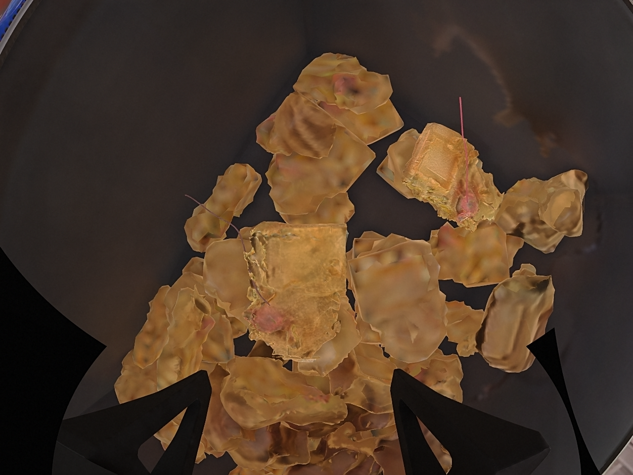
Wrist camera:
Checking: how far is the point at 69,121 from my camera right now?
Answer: 8.8 cm
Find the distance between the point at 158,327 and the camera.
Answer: 26.4 cm
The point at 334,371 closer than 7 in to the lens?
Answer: no
